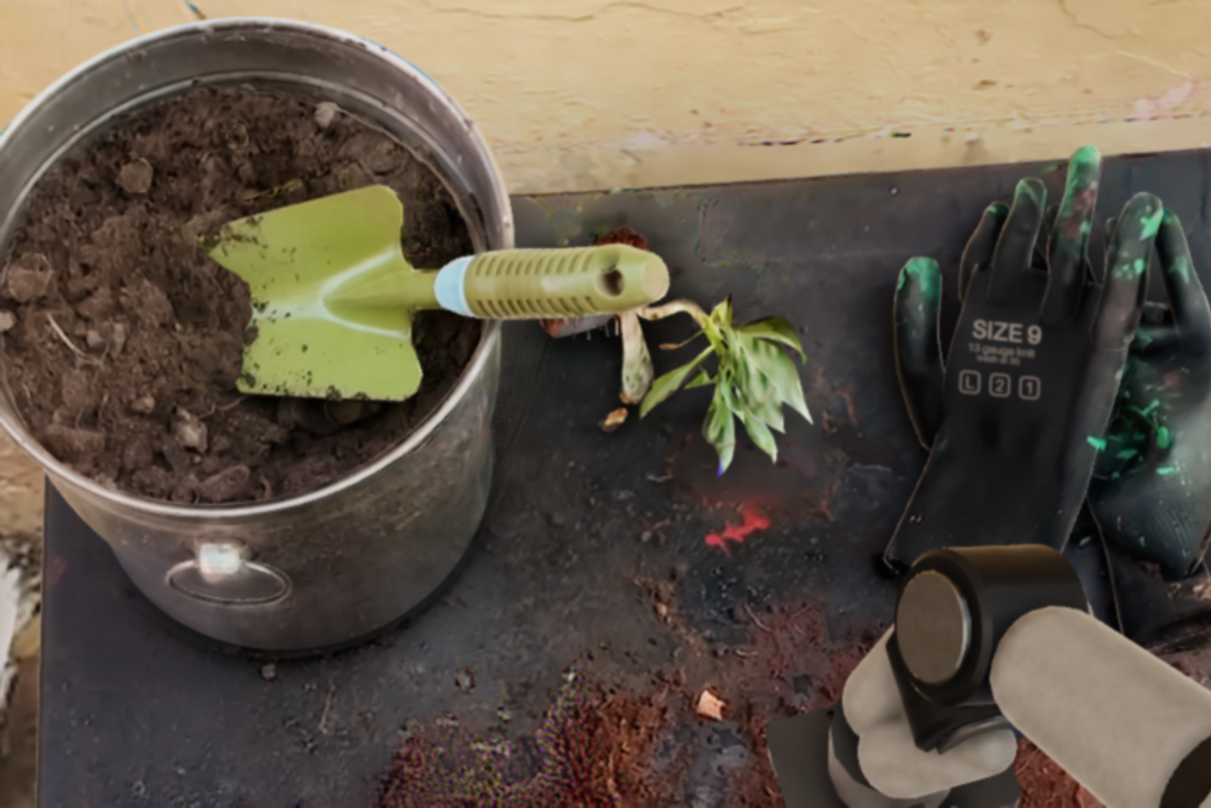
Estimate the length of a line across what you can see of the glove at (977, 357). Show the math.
True size: about 11.5 cm
Edges: (894, 341), (1118, 385)
Apparent size = sqrt((1118 - 894)^2 + (385 - 341)^2) = 228 px
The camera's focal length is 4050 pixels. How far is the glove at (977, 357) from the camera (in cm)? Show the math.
Distance from the camera = focal length * true size / apparent size = 4050 * 11.5 / 228 = 204.3 cm
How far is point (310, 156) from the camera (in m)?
1.873
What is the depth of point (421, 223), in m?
1.865
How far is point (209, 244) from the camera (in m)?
1.859
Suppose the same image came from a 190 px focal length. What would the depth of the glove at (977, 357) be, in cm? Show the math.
Distance from the camera = focal length * true size / apparent size = 190 * 11.5 / 228 = 9.6 cm
